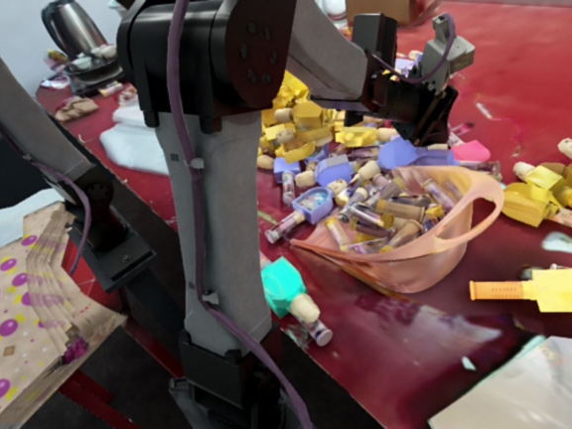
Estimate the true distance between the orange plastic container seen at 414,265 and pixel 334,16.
48.2 inches
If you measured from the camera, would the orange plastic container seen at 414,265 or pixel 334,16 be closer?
The orange plastic container seen at 414,265
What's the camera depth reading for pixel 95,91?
52.6 inches
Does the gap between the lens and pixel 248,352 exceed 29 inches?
Nope
